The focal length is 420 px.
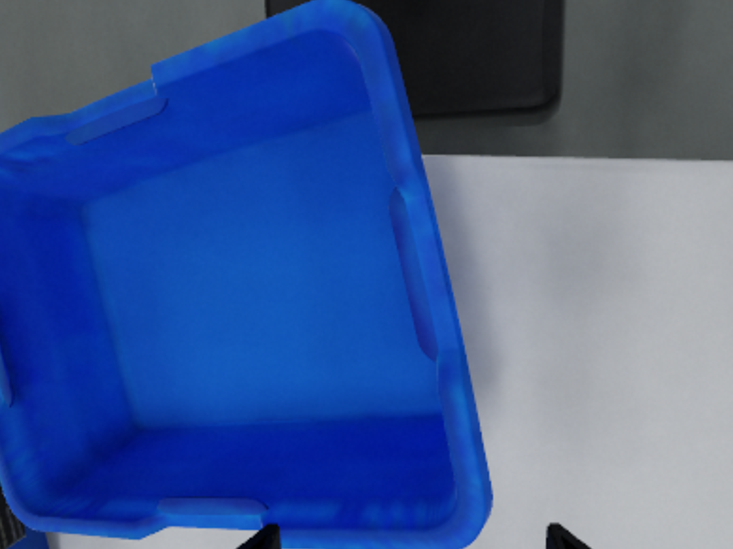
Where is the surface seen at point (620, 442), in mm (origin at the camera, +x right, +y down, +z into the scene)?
(138, 89, 218)

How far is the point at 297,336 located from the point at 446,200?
0.135 meters

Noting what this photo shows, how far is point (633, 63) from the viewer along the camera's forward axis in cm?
77.7

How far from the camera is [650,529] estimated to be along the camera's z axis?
220 mm

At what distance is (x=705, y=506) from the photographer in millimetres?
206

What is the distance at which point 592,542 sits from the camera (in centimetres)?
23.5

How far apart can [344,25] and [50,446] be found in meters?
0.340

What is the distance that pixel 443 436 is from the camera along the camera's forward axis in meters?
0.235

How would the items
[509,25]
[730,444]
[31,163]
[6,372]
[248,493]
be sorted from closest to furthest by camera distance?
[730,444] → [248,493] → [31,163] → [6,372] → [509,25]

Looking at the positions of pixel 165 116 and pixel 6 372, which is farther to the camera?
pixel 6 372

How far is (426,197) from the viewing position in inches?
6.63

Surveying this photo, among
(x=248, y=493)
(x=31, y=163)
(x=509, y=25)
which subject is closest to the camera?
(x=248, y=493)

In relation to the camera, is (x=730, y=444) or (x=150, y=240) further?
(x=150, y=240)

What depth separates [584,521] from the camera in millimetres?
234

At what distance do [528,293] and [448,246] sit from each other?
0.168 feet

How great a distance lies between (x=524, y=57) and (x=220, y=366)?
0.644m

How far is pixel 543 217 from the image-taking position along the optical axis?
21.3 cm

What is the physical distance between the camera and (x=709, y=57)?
723 millimetres

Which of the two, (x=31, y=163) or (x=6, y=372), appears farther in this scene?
(x=6, y=372)

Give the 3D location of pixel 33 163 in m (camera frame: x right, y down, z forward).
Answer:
(-0.198, -0.069, 0.275)

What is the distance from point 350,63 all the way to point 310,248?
120 mm

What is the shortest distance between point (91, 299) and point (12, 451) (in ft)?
0.351

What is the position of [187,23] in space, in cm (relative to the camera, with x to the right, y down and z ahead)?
(-49.2, -71.8, 121.0)
